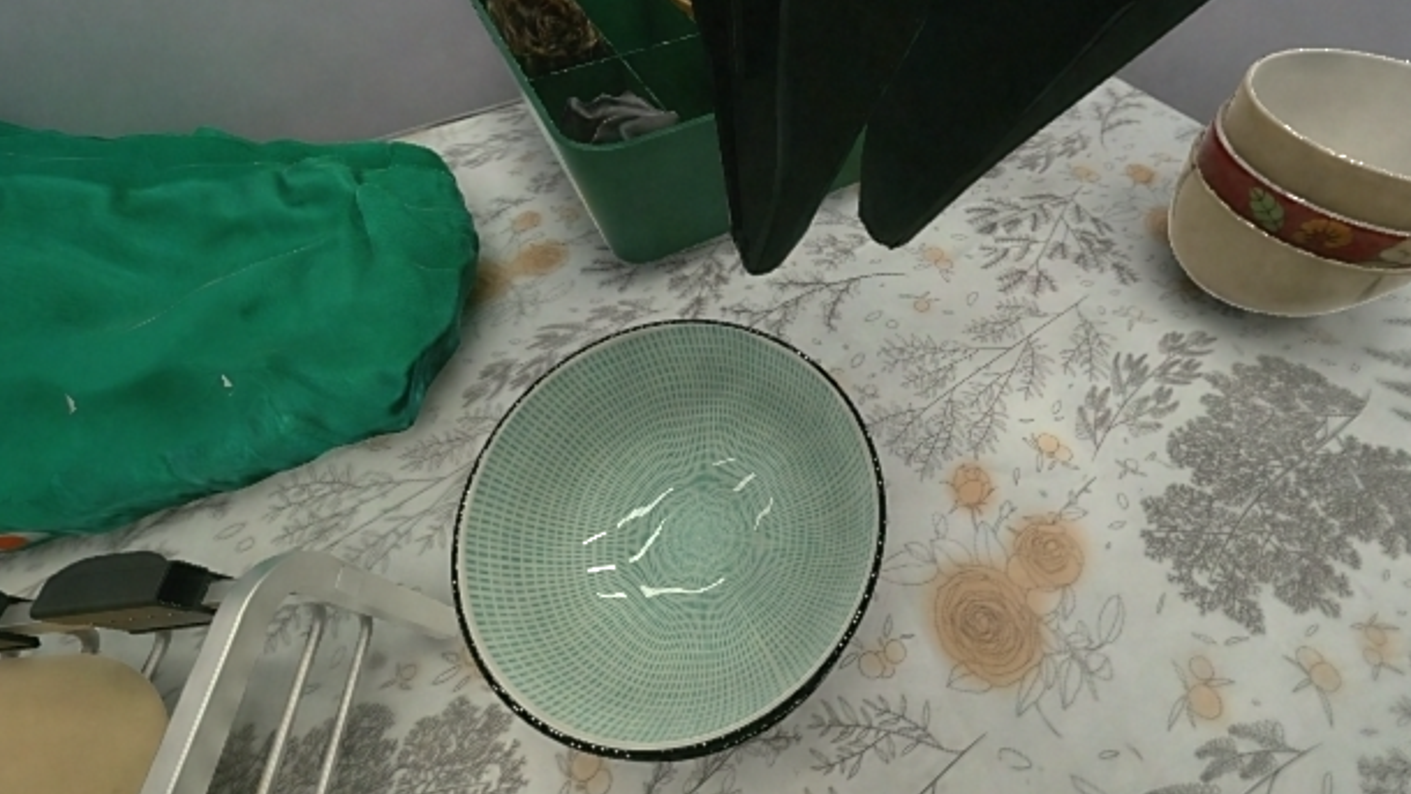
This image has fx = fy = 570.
1. How wide is the pale green bowl seen at (662, 545), for grasping purposes?
11.2 centimetres
